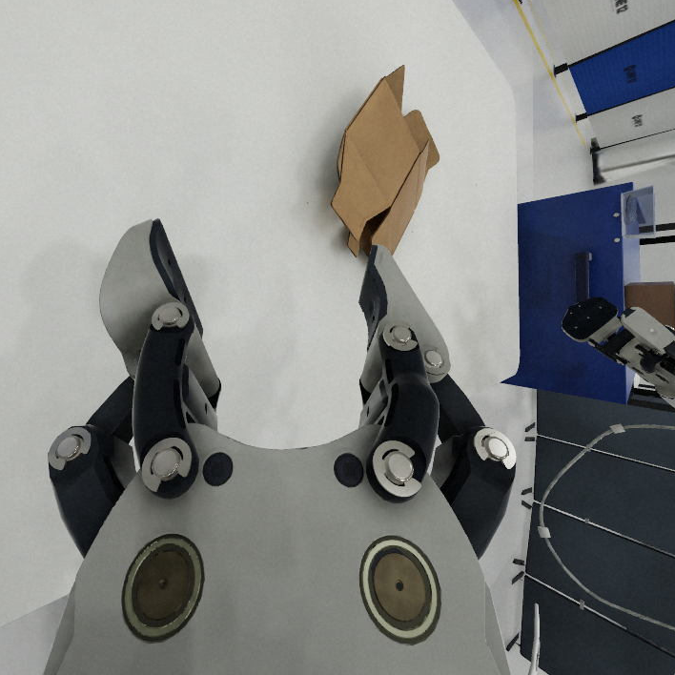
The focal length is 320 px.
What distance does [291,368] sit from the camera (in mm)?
255

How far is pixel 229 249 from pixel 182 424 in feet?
0.54

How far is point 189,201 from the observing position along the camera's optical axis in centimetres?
17.5

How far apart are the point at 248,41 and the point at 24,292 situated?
0.731 feet

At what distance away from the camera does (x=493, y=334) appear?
2.034 feet

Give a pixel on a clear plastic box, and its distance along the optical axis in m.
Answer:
(633,225), 0.651 m

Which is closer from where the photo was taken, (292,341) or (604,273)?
(292,341)

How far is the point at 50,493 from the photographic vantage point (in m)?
0.14

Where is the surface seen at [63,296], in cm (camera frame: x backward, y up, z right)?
(-13.3, 2.2, -13.6)

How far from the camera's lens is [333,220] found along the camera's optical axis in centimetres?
27.8

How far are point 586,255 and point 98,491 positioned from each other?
82.6cm

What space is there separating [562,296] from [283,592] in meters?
0.85

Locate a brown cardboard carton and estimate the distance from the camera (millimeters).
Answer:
(391, 173), 273 millimeters

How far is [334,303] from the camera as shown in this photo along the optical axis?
28.8 centimetres

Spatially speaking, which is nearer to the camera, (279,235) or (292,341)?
(279,235)

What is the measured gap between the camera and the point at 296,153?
0.775 feet

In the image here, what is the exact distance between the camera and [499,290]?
0.64 meters

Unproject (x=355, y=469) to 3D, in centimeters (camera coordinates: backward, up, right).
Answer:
(-6.9, -2.4, 0.2)
